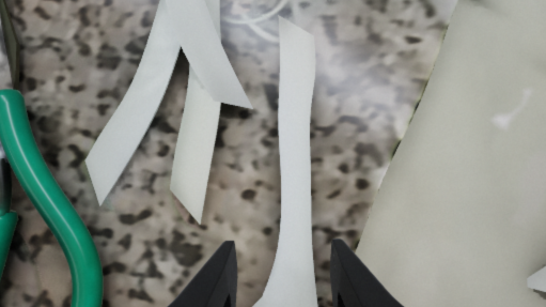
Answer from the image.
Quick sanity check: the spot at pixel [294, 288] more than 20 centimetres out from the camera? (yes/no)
no

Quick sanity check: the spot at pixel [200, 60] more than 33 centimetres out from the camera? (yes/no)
no

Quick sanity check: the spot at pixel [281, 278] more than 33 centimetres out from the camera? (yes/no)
no

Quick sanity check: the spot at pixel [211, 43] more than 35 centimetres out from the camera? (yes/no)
no

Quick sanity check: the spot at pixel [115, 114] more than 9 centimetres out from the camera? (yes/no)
yes

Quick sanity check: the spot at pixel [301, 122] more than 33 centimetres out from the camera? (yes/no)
no

